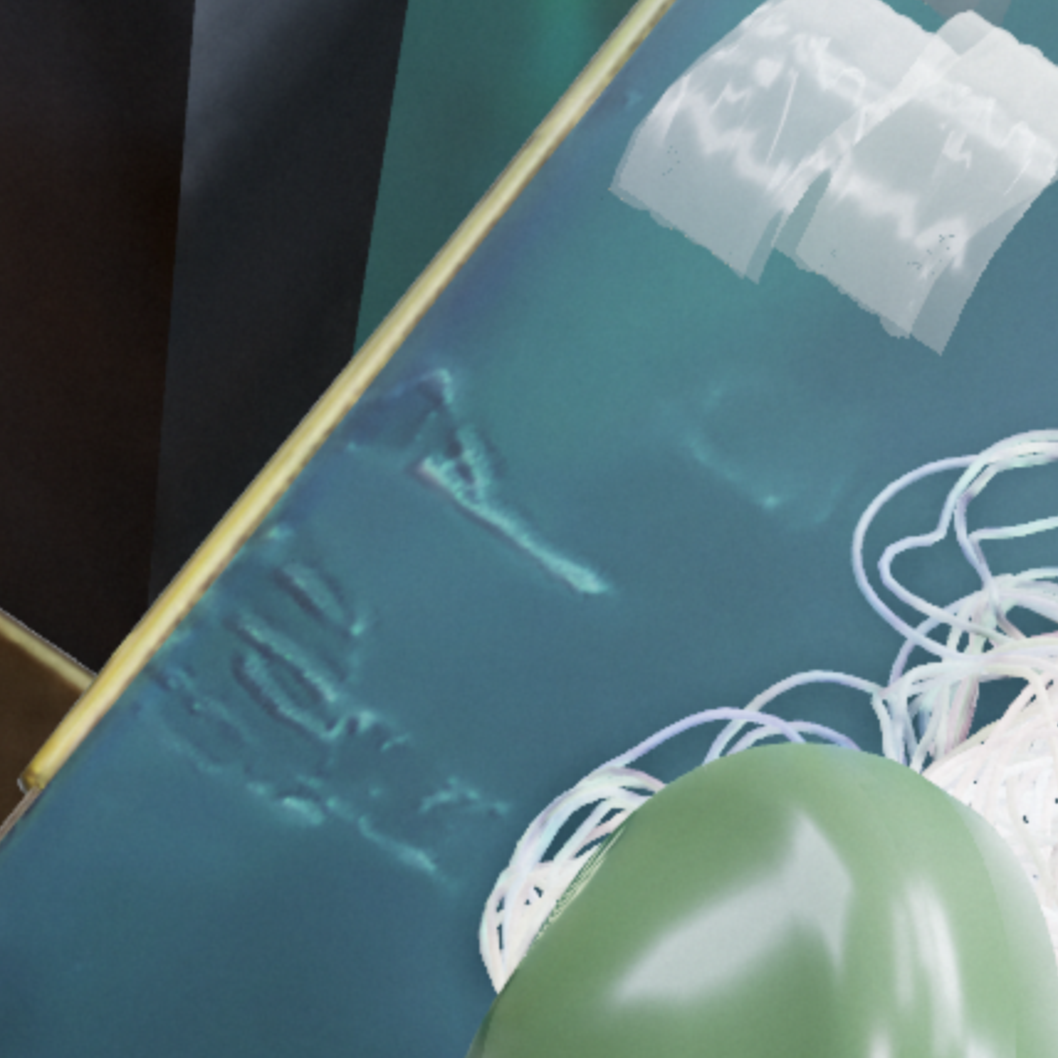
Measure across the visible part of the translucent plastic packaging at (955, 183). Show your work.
True size ≈ 4.6 cm
Opposite edges: (880, 123), (1012, 229)
Size in pixels = sqrt((1012 - 880)^2 + (229 - 123)^2) = 169 px
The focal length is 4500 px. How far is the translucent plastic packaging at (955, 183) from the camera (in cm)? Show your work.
Distance from the camera = focal length * true size / size in pixels = 4500 * 4.6 / 169 = 122.5 cm
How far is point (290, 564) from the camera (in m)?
1.195
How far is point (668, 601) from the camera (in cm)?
118.9
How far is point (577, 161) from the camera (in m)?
1.240
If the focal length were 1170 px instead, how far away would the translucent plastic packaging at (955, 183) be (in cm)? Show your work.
Distance from the camera = focal length * true size / size in pixels = 1170 * 4.6 / 169 = 31.8 cm
